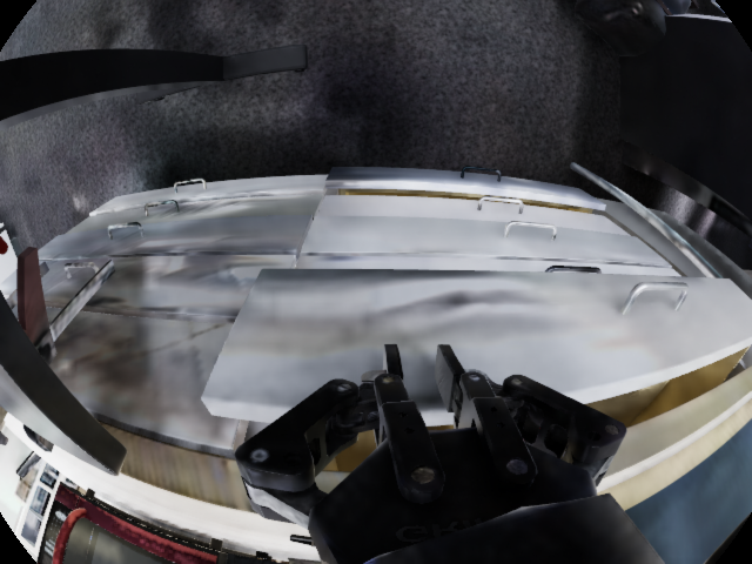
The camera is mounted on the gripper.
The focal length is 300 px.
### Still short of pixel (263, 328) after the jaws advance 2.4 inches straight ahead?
no

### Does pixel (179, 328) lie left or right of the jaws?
Left.

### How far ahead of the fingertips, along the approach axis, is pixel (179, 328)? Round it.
Around 5 inches forward.

